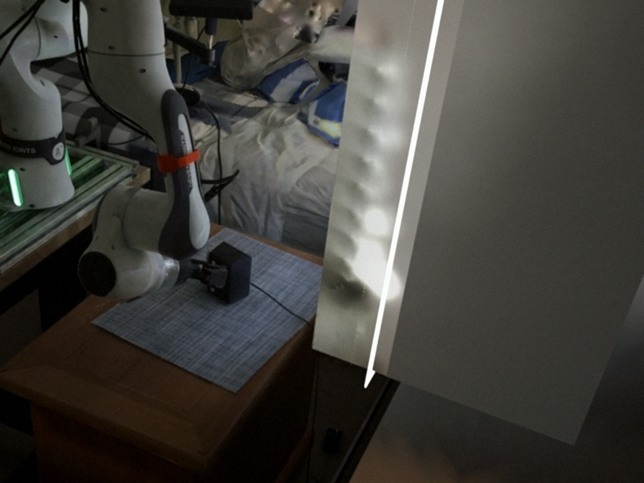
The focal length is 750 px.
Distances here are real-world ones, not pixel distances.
Pixel (x=358, y=396) and pixel (x=195, y=138) are 0.90 m apart.
Going straight from pixel (x=180, y=355) to pixel (x=273, y=260) covers 0.38 m.
In camera coordinates, pixel (x=256, y=100) has a depth of 2.51 m.
The camera sees pixel (x=371, y=417) at a depth of 2.11 m.
The direct distance between pixel (x=371, y=417) and pixel (x=471, y=227) works out to 1.18 m.
